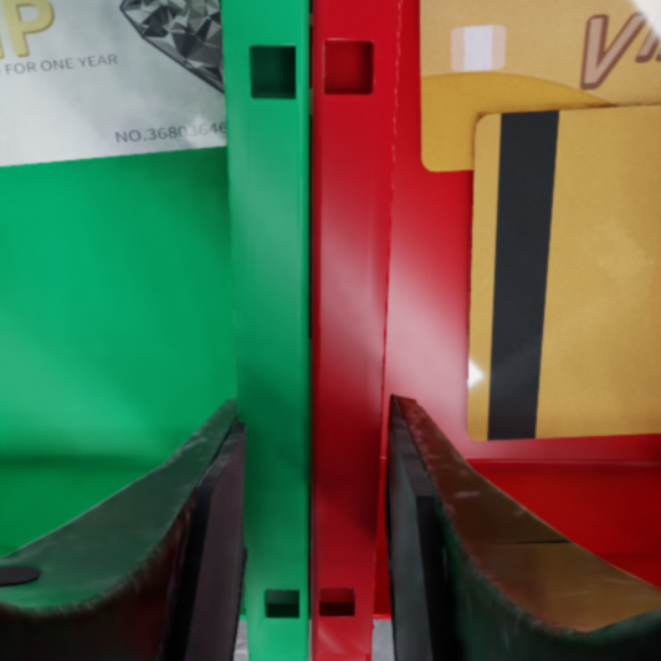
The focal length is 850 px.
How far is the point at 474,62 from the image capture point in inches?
6.97

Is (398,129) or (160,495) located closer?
(160,495)

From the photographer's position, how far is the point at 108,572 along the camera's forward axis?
0.239ft

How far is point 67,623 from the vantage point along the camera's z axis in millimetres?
55

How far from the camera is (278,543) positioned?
140 millimetres

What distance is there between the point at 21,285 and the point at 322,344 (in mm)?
109

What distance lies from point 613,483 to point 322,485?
0.12 metres

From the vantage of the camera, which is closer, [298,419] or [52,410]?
[298,419]

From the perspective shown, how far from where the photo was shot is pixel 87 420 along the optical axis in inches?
8.68

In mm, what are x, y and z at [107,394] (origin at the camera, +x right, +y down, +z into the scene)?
(-57, 16, 217)

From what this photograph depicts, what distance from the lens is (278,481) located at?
13.4cm

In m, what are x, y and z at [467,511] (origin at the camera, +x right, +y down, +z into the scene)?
(0.015, 0.020, 0.093)

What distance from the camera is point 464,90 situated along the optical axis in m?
0.18

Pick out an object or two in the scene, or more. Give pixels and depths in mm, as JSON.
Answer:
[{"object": "gold card", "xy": [556, 257], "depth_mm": 197}]

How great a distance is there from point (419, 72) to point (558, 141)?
34mm

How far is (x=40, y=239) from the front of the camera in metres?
0.20

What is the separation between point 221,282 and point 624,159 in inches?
3.74

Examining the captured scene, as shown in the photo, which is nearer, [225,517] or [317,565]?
[225,517]
